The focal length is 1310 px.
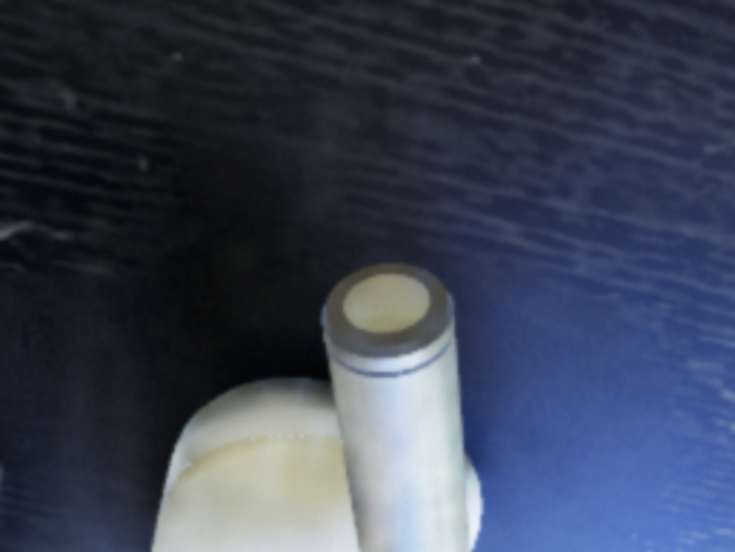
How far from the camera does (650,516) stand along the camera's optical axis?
276 mm

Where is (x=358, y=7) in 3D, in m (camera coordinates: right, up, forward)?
(-0.001, 0.044, 0.215)

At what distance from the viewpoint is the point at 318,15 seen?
0.22 metres

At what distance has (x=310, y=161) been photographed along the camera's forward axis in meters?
0.23

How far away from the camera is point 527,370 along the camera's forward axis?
25.7 cm

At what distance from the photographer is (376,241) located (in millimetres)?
244

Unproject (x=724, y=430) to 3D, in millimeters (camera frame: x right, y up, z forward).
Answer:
(72, -31, 258)

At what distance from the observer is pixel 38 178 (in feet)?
0.81

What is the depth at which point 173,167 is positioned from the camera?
0.790ft

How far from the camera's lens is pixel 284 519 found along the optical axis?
0.814 feet

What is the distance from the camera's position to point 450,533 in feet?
0.35
